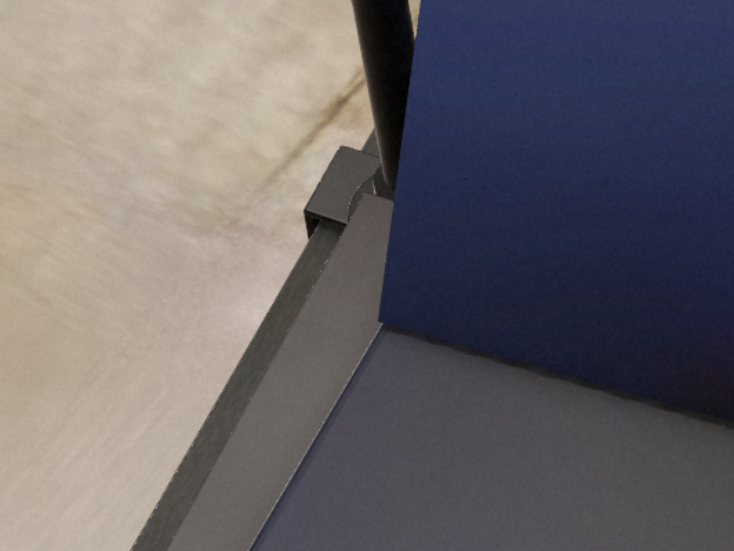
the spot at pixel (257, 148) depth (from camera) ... 283 cm
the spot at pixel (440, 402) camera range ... 164 cm
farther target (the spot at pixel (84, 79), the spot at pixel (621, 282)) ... the spot at pixel (84, 79)
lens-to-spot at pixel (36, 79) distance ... 290 cm
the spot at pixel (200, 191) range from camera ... 282 cm
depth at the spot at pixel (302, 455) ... 167 cm
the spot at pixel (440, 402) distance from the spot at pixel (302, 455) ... 7 cm
